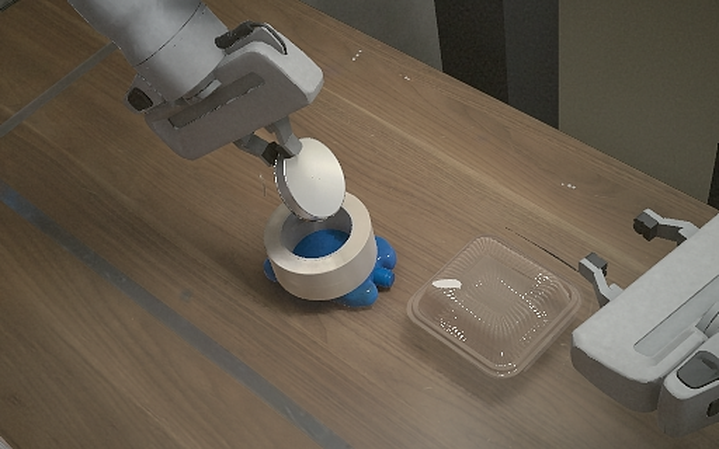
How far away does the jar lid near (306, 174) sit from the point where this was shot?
around 988 millimeters
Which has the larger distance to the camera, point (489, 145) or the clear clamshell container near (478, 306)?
point (489, 145)
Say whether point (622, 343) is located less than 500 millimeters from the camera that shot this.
no
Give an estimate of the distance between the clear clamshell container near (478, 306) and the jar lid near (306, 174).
around 213 millimeters
